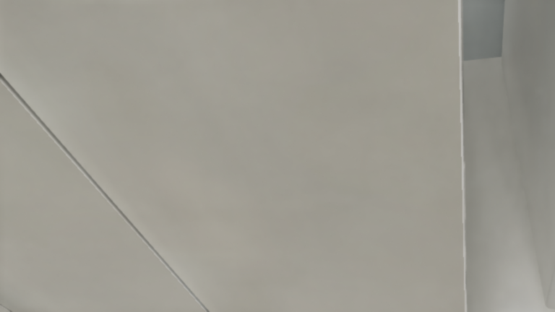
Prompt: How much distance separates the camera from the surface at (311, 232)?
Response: The z-distance from the camera to the surface at (311, 232) is 49.9 centimeters.

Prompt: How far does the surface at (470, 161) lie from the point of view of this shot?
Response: From where the picture was taken, the surface at (470, 161) is about 109.0 centimeters away.

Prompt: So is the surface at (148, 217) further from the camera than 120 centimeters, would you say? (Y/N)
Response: N

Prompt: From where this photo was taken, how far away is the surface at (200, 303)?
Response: The surface at (200, 303) lies at roughly 66.8 centimeters from the camera.

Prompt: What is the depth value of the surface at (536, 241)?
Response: The range from the camera to the surface at (536, 241) is 91.8 centimeters.

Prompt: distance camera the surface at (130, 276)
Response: Looking through the camera, the surface at (130, 276) is about 62.8 centimeters away.

